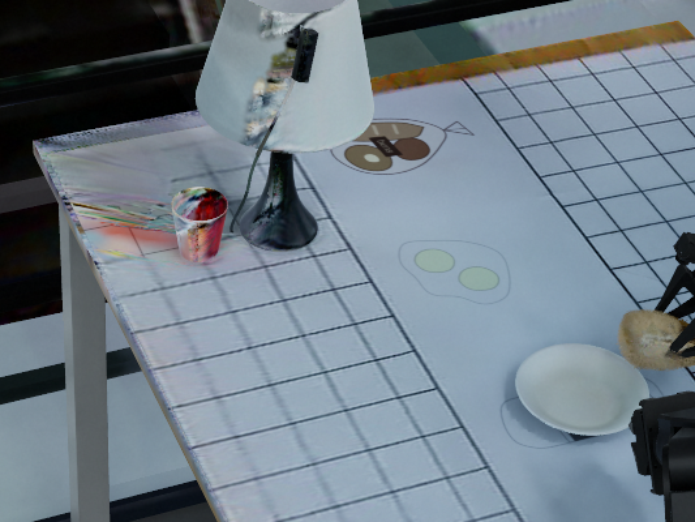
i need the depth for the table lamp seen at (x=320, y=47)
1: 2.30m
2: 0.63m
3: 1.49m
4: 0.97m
1
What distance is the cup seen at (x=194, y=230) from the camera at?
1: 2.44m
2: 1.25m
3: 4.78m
1
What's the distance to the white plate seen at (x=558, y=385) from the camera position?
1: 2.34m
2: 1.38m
1
